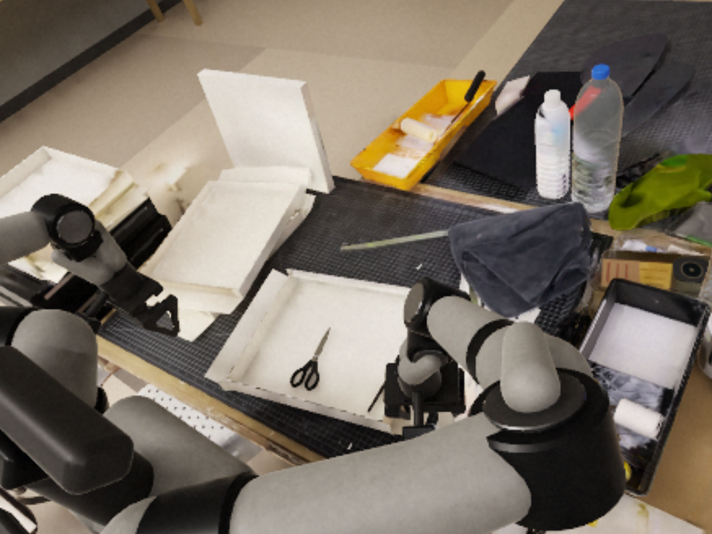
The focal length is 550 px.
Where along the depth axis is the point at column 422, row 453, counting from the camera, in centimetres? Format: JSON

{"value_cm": 31.9}

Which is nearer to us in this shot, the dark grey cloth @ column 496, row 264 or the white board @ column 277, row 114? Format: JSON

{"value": "dark grey cloth"}

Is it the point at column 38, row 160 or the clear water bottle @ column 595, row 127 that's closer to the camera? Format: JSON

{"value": "clear water bottle @ column 595, row 127"}

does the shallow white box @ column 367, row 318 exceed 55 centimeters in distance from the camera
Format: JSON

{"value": true}

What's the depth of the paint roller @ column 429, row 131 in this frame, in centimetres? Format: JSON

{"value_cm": 126.3}

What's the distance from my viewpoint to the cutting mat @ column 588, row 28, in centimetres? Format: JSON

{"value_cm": 149.6}

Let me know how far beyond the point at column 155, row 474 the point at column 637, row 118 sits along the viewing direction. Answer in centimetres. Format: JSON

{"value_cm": 70.2}

